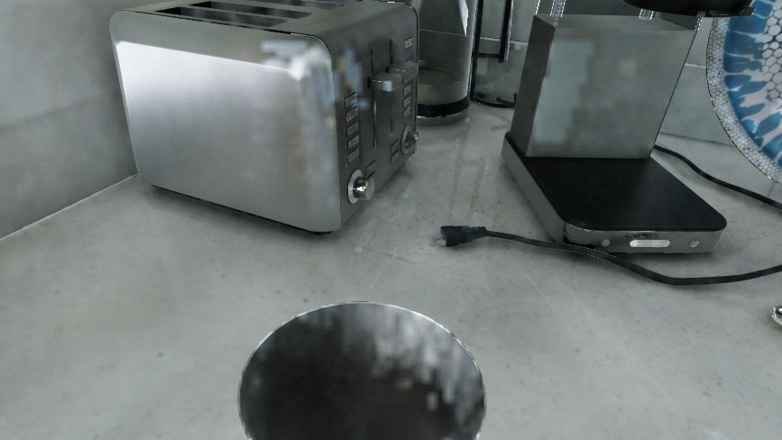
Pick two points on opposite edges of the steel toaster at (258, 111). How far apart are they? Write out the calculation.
Real span ~ 33.6 cm
Endpoints: (126, 115), (417, 108)
Span in pixels = sqrt((417 - 126)**2 + (115 - 108)**2) = 291 px
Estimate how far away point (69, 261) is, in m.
0.485
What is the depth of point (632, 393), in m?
0.371
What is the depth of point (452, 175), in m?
0.671
